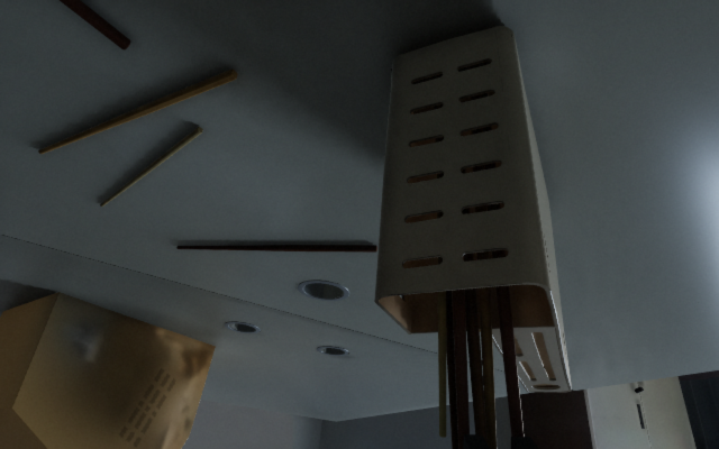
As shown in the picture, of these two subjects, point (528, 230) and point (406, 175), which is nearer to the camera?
point (528, 230)

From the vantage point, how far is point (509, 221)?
0.19 m

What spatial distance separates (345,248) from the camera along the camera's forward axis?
51.6cm

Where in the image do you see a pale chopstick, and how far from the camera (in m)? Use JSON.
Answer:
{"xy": [169, 154], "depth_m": 0.394}

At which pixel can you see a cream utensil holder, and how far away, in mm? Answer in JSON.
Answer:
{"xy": [403, 165], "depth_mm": 234}

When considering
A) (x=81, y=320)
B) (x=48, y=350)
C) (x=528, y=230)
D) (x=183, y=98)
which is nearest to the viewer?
(x=528, y=230)

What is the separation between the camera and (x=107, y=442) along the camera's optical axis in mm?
767

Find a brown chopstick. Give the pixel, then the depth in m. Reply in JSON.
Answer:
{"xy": [283, 248], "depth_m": 0.530}

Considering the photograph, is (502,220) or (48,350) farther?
(48,350)

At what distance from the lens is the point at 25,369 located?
70.6cm

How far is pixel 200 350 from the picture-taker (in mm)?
955

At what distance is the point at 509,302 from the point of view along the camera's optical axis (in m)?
0.22

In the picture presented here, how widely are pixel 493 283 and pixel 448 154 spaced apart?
0.07 m

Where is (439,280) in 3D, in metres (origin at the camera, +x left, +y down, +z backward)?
(-0.034, 0.024, -0.192)

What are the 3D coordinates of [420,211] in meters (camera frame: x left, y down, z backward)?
(-0.029, -0.006, -0.214)

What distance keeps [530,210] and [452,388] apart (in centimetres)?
9.5

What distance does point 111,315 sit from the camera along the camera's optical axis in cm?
82.7

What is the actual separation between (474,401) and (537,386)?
0.16 m

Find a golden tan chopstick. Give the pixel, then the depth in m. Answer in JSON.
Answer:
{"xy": [191, 92], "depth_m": 0.326}

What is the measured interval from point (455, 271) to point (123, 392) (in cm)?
82.1

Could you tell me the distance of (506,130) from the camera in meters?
0.22
